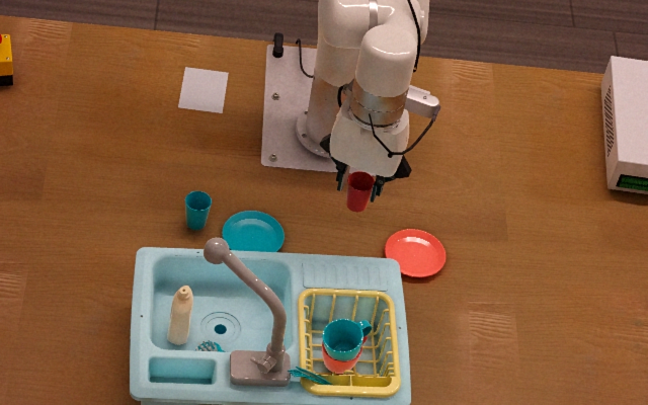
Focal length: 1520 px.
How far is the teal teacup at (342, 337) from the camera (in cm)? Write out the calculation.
Actual size ~ 6.2 cm
Edge pixels: (332, 357), (352, 321)
Size in pixels = sqrt((352 - 332)**2 + (357 - 321)**2) = 41 px
Distance = focal length * actual size / size in pixels = 1520 * 6.2 / 41 = 229.9 cm
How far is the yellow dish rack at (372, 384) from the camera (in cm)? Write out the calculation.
Actual size ~ 14.4 cm
Edge pixels: (298, 343), (397, 343)
Size in pixels = 397 - 298 = 99 px
Distance = focal length * actual size / size in pixels = 1520 * 14.4 / 99 = 221.1 cm
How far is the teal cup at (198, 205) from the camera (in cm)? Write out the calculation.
Actual size ~ 6.1 cm
Edge pixels: (198, 191), (198, 229)
Size in pixels = 229 - 191 = 38 px
Distance = focal length * actual size / size in pixels = 1520 * 6.1 / 38 = 244.0 cm
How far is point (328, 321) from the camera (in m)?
2.278
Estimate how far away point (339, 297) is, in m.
2.243
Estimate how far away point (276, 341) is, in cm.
206.6
